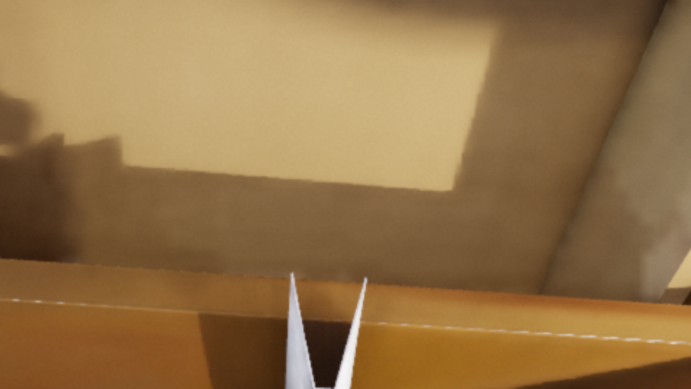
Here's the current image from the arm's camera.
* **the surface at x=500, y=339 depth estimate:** 23 centimetres.
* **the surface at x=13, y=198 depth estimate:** 34 centimetres.
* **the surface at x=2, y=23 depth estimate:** 28 centimetres.
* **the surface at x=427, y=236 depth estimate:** 36 centimetres.
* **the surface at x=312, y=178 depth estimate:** 34 centimetres.
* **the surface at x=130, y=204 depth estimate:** 35 centimetres.
